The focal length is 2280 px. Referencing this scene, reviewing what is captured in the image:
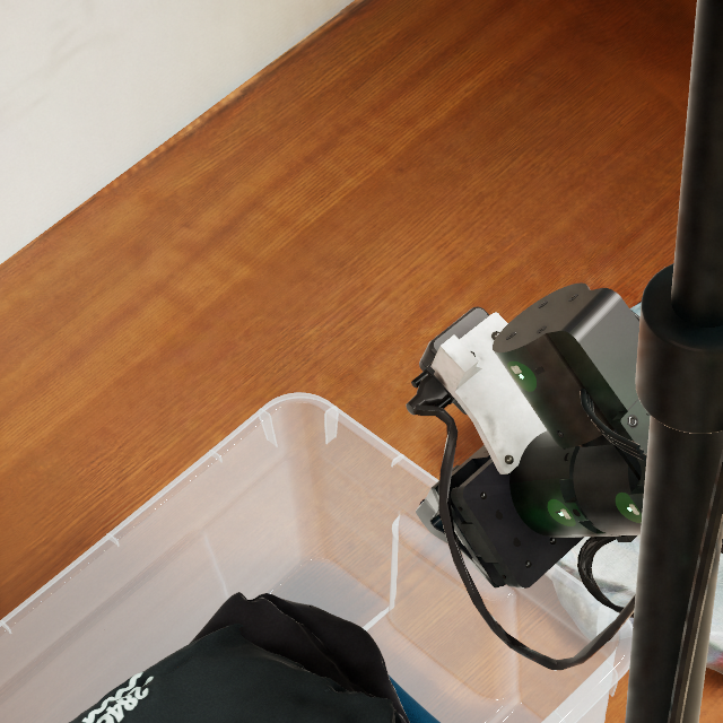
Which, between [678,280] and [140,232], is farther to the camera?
[140,232]

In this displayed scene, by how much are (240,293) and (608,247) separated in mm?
260

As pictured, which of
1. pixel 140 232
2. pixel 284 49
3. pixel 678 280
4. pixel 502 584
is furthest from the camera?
pixel 284 49

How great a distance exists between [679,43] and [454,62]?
0.563 ft

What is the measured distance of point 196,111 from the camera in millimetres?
1713

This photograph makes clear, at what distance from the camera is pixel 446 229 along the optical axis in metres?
1.620

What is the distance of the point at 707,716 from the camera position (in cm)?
133.9

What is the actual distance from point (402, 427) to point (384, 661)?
0.221 metres

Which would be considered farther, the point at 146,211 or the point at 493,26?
the point at 493,26

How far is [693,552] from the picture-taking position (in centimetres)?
64.7

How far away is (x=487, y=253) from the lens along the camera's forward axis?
1601 mm

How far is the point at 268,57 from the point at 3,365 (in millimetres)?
346

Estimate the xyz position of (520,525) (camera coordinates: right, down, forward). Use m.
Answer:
(0.082, 0.085, 1.182)

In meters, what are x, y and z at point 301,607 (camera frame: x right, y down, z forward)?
(-0.035, 0.144, 1.332)

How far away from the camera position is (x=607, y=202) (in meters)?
1.626

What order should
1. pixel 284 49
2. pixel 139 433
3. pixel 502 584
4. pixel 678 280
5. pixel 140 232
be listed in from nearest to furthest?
1. pixel 678 280
2. pixel 502 584
3. pixel 139 433
4. pixel 140 232
5. pixel 284 49

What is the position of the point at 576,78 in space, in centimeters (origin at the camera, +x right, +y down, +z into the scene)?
(16.2, -21.3, 171.6)

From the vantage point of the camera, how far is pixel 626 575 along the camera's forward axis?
1359 millimetres

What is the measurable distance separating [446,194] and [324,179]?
0.092 m

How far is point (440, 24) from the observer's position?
1.769m

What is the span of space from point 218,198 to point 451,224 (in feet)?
0.567

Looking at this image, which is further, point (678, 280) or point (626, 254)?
point (626, 254)

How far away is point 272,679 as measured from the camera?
4.136 feet
